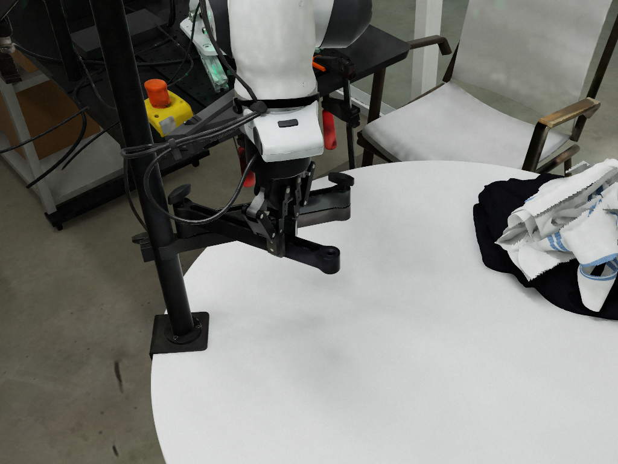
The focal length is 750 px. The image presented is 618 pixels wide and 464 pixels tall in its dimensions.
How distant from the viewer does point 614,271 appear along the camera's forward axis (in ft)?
3.52

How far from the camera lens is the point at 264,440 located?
3.264ft

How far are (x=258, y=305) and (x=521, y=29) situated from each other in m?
1.25

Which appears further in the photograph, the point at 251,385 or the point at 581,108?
the point at 581,108

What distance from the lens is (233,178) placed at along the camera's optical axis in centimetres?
263.1

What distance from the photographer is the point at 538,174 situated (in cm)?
140.3

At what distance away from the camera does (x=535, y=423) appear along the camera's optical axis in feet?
3.27

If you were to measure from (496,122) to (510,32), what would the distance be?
24.6 centimetres

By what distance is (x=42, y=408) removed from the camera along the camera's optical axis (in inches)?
75.51

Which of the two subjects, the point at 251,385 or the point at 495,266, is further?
the point at 495,266

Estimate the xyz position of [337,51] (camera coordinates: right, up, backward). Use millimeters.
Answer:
(57, 358, -1478)

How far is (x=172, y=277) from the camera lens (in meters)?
1.05

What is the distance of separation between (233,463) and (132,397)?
1.03 meters

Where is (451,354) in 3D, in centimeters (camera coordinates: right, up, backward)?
(20.8, -17.8, -109.1)

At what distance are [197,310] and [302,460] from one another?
0.32 meters

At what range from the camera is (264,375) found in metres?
1.08

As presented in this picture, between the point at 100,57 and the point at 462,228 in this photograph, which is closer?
the point at 462,228
